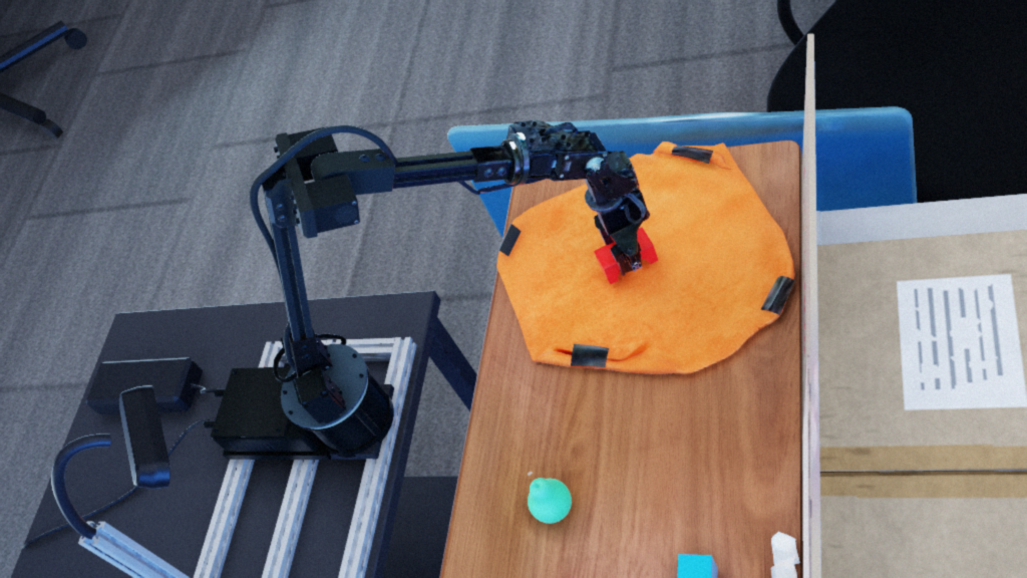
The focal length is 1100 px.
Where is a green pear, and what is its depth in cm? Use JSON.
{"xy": [553, 492], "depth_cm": 102.6}
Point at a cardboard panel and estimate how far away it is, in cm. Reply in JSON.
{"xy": [812, 542], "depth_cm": 79.9}
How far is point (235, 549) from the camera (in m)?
1.211
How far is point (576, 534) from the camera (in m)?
1.039
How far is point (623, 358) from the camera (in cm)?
112.4
